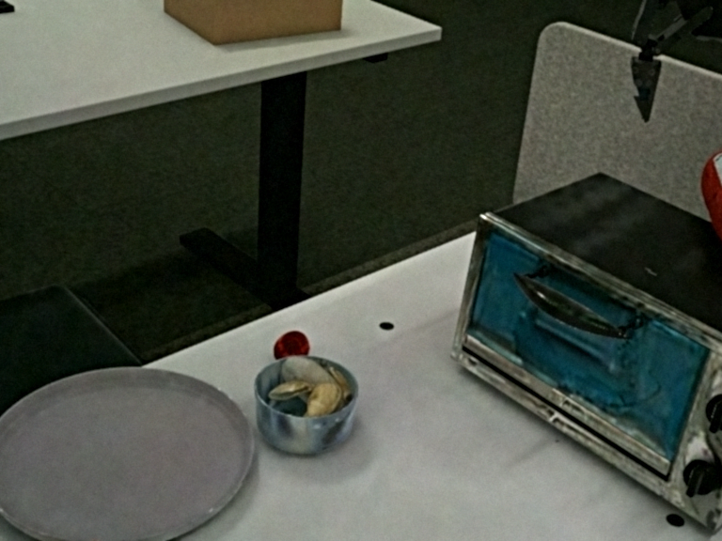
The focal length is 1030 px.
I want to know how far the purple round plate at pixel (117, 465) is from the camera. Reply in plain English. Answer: The estimated depth of the purple round plate at pixel (117, 465) from the camera is 3.5ft.
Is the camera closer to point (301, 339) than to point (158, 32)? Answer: yes
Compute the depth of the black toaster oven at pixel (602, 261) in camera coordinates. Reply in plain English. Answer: Measured from the camera, the black toaster oven at pixel (602, 261) is 3.6ft away.
